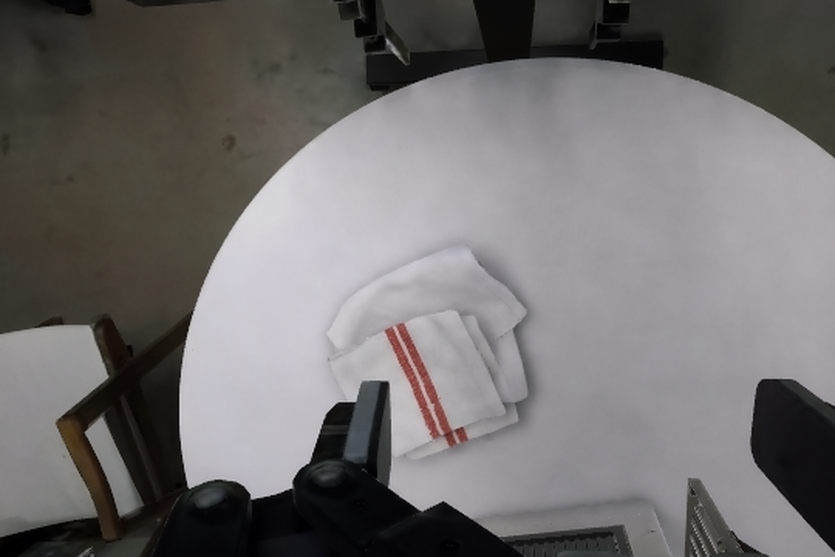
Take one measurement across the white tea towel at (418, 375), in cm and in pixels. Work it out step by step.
Physical size ≈ 15.9 cm
Endpoints: (398, 325), (447, 448)
Size in the image = sqrt((447 - 398)^2 + (448 - 325)^2) = 132 px
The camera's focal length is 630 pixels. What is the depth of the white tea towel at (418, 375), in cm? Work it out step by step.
Distance = focal length * physical size / size in the image = 630 * 15.9 / 132 = 75.9 cm
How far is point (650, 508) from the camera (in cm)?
72.6
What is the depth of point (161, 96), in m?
1.553
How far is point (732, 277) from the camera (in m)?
0.689
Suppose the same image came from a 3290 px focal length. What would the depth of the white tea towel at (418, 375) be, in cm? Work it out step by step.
Distance = focal length * physical size / size in the image = 3290 * 15.9 / 132 = 396.3 cm
